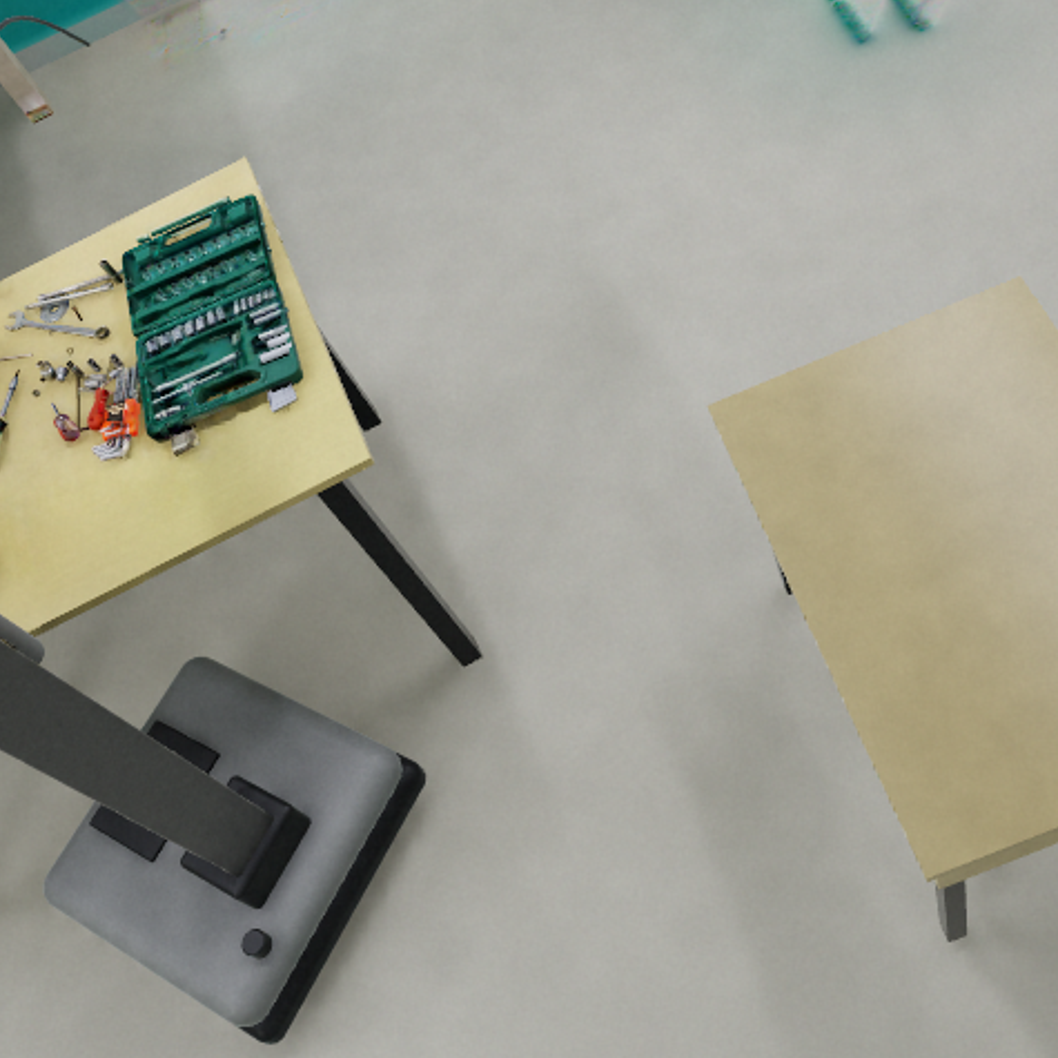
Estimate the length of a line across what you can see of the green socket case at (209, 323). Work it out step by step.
True size ≈ 24.3 cm
Endpoints: (136, 342), (284, 305)
Size in the image = √((284 - 136)² + (342 - 305)²) = 153 px
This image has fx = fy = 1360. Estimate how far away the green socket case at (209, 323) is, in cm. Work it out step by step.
Depth = focal length · true size / size in the image = 1360 · 24.3 / 153 = 216.0 cm
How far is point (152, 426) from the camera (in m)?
1.973
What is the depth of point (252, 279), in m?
2.074
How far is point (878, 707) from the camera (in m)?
1.666
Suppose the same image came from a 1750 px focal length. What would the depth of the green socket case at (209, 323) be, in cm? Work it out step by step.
Depth = focal length · true size / size in the image = 1750 · 24.3 / 153 = 277.9 cm
